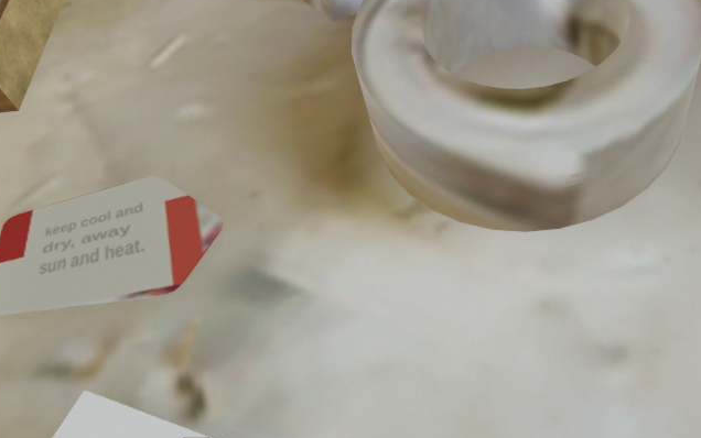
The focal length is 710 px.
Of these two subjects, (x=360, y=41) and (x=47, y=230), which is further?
(x=47, y=230)

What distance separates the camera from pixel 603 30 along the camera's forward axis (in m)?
0.265

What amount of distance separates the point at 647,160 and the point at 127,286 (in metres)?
0.188

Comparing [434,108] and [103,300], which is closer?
[434,108]

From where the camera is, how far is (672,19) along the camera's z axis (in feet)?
0.748

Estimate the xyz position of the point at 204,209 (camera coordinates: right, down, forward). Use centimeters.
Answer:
(-5.5, -0.3, 28.2)

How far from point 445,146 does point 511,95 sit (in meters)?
0.027

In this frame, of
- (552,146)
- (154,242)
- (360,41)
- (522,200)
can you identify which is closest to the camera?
(552,146)

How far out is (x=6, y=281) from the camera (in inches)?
11.09

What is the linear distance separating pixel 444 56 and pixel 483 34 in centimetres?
2.2

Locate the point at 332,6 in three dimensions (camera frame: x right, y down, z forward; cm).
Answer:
(-0.7, -9.6, 33.0)

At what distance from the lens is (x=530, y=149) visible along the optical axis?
21.0cm

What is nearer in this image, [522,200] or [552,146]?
[552,146]

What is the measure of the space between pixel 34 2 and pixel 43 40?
0.68 inches

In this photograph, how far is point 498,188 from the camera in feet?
0.749

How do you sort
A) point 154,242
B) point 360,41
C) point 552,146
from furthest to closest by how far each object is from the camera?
point 154,242, point 360,41, point 552,146

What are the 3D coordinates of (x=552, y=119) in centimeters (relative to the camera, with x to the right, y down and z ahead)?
(6.2, -3.1, 21.4)

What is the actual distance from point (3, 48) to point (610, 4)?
26.1cm

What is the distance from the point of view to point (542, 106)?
0.218 metres

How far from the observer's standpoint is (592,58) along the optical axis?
28.3 centimetres

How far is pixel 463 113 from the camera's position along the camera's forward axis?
22.3 centimetres

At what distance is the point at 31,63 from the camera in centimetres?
35.6

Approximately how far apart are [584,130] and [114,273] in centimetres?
17.5
